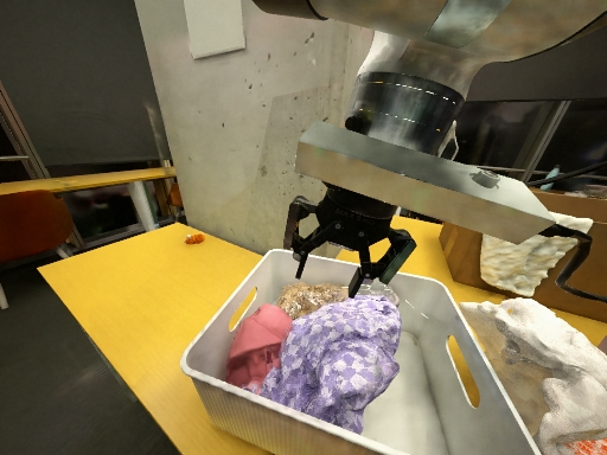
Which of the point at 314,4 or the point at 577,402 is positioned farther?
the point at 577,402

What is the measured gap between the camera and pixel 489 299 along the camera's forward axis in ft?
1.90

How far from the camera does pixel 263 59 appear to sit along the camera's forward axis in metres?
0.48

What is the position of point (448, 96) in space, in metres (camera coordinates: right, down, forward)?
(0.097, -0.088, 0.129)

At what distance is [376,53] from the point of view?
13.8cm

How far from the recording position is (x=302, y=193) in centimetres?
56.6

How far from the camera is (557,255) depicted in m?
0.50

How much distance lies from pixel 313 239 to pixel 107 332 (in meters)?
0.55

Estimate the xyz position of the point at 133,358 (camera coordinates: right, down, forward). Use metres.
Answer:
(-0.343, 0.264, 0.387)

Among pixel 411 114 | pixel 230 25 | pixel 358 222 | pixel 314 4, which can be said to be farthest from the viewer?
pixel 230 25

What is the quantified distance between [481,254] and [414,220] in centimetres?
60.2

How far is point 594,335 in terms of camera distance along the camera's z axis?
48.0 centimetres

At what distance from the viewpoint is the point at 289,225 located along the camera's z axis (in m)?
0.22

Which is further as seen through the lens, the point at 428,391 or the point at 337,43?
the point at 337,43

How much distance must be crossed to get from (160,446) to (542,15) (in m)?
1.38

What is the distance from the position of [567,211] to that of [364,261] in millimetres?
1044

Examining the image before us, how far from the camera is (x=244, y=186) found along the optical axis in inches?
26.43
